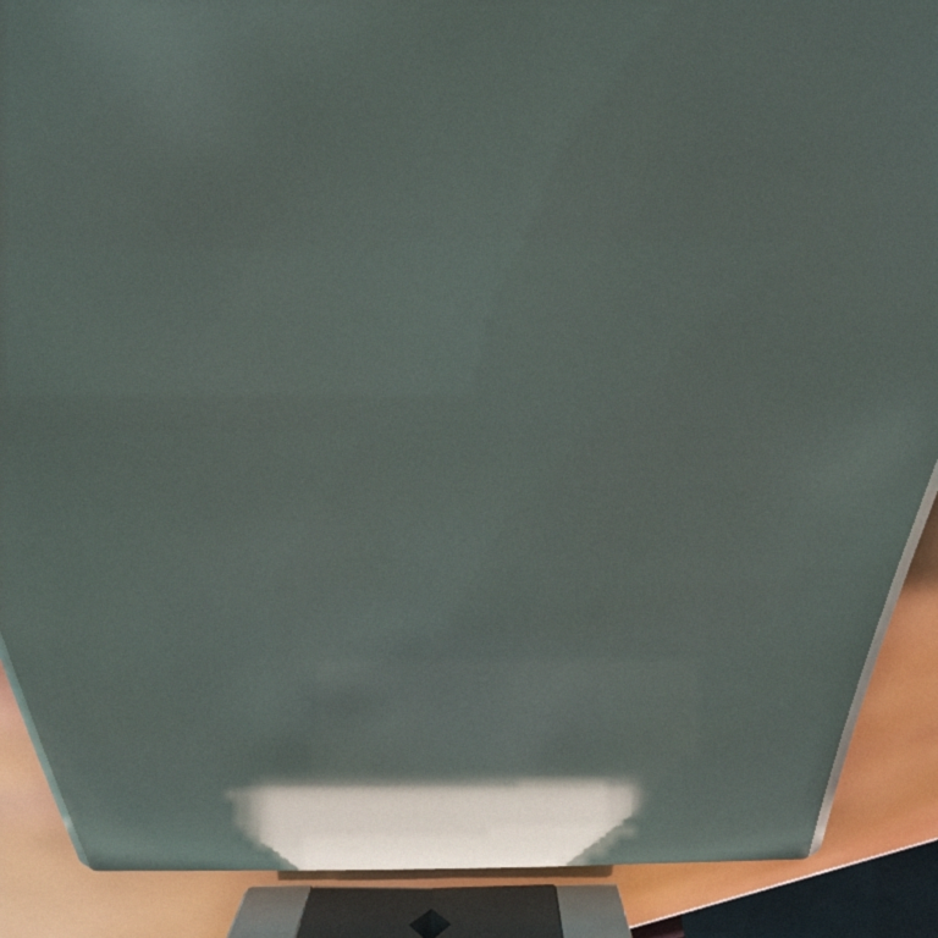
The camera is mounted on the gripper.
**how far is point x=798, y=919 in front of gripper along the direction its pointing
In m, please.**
0.093

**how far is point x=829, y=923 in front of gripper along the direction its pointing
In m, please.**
0.089

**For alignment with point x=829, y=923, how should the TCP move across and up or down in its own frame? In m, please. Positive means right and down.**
(0.064, 0.050)

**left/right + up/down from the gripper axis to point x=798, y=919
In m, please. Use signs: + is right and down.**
(0.060, 0.051)

